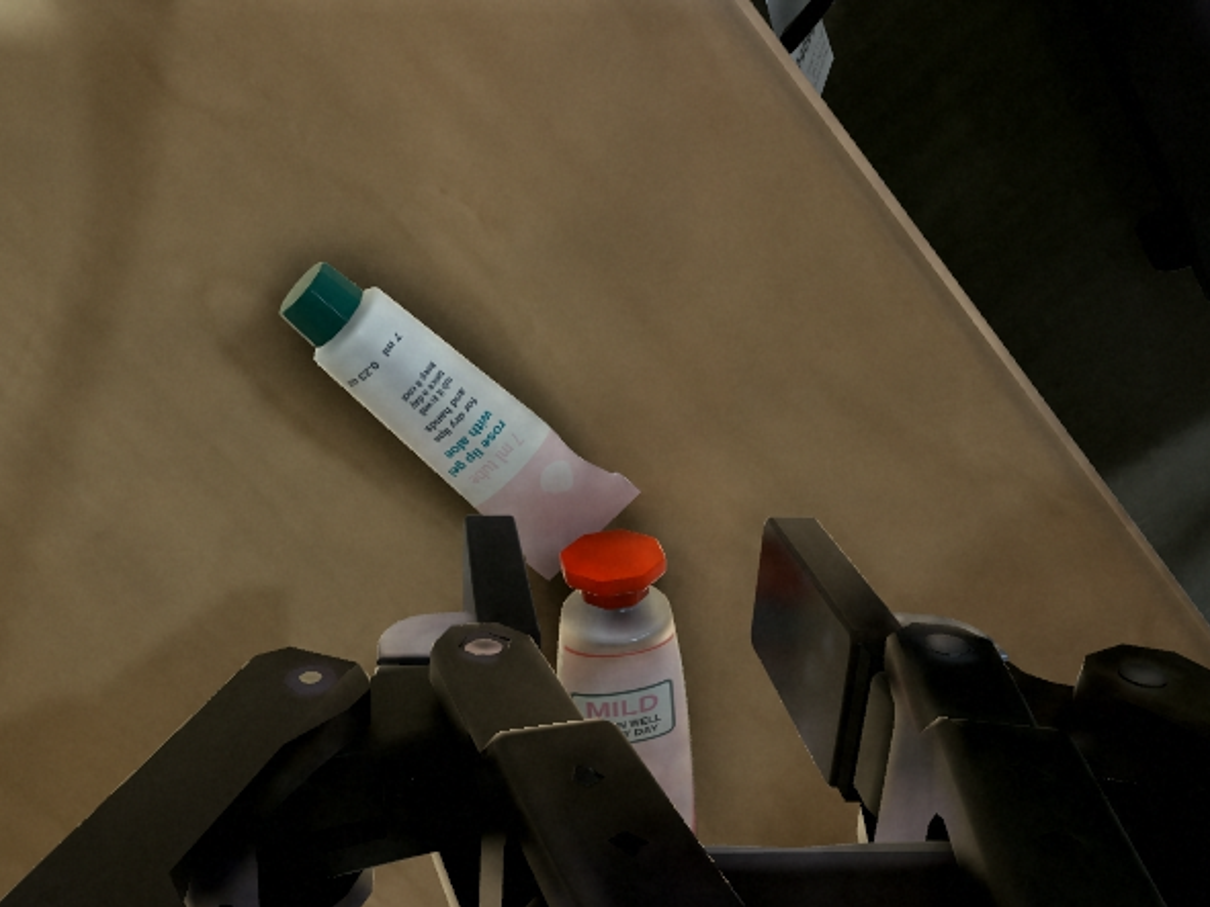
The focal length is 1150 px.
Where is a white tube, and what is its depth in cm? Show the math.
Position in the image: (465, 412)
Opposite edges: (436, 471), (503, 389)
Size in the image = sqrt((503 - 436)**2 + (471 - 389)**2) = 106 px
Actual size ~ 1.8 cm
Depth = focal length * actual size / size in the image = 1150 * 1.8 / 106 = 19.5 cm
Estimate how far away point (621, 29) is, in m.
0.176
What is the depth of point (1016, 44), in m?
0.903
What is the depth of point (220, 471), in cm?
20.1
